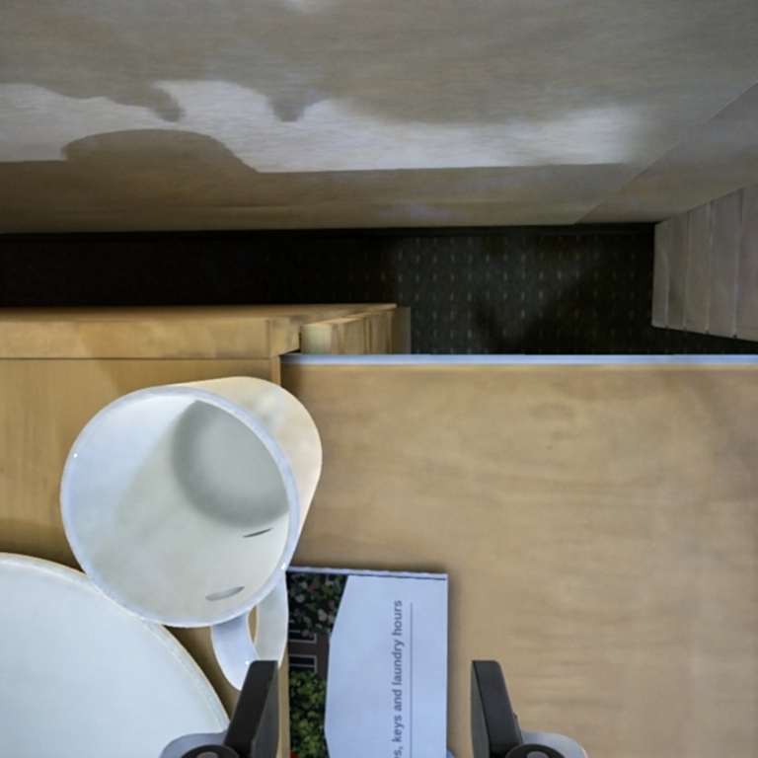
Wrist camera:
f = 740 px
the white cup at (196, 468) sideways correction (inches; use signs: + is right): -3.6
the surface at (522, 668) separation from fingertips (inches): 9.8
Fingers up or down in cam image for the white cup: up
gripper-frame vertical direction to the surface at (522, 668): down
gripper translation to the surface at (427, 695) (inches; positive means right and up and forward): +1.1, -4.7, +8.4
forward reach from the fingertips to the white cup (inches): 7.5
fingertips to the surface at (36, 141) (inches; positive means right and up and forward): -7.8, +7.4, +10.5
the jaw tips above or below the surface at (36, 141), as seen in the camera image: below
